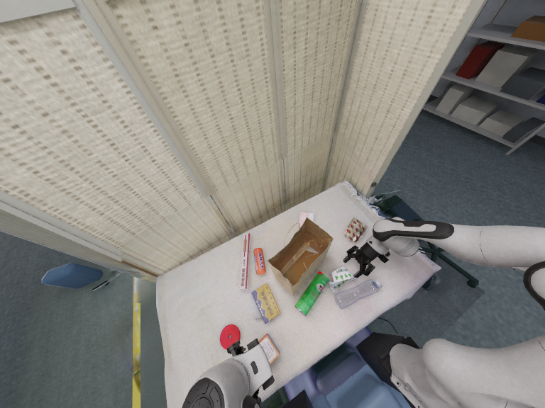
Need depth of the long white box @ (245,282) from the camera. [centimeters] Round it. Write numbers in words. Answer: ninety-one centimetres
Need depth of the green chip canister @ (308,295) from the camera. [centimeters] Round it. Write numbers in words. Answer: eighty-three centimetres
Need depth of the brown paper bag @ (298,262) from the camera. [centimeters] Round it. Write numbers in words. Answer: ninety-eight centimetres
Need depth of the surface at (107,129) from the camera. [centimeters] Round it. Write numbers in words. Answer: fifty centimetres
Need depth of the surface at (162,282) from the camera. [centimeters] Round it. Write numbers in words. Answer: ninety-eight centimetres
